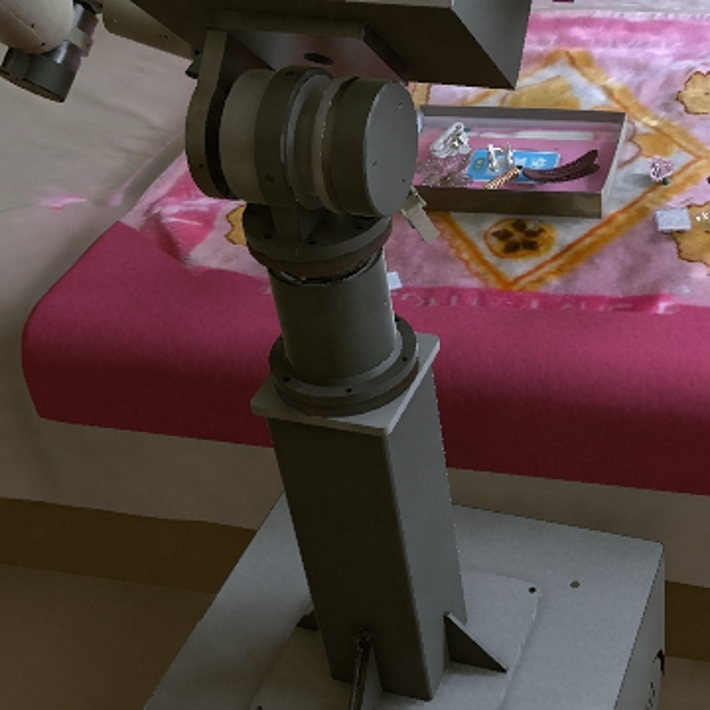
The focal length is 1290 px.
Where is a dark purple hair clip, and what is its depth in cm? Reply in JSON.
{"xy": [543, 176], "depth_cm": 177.7}
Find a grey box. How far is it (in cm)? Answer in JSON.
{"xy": [494, 202], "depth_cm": 173.4}
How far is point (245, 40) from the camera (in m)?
1.030
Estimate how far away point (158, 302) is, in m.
1.645
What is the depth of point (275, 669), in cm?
141.8
